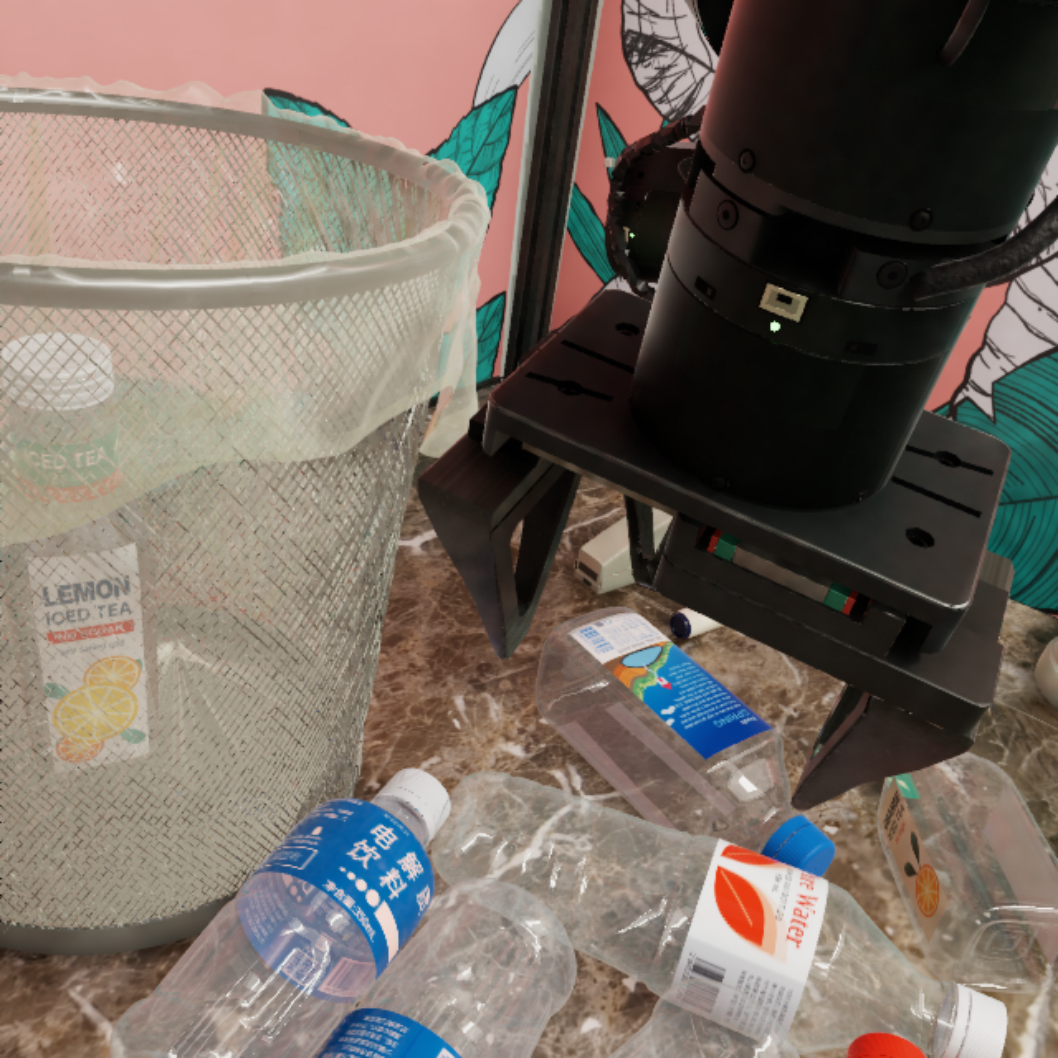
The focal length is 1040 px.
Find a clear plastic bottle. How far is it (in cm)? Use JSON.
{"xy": [710, 782], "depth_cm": 47.3}
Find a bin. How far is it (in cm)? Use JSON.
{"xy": [371, 615], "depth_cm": 41.2}
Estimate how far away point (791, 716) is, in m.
0.607
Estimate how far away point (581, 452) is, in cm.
20.6
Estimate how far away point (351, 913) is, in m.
0.380
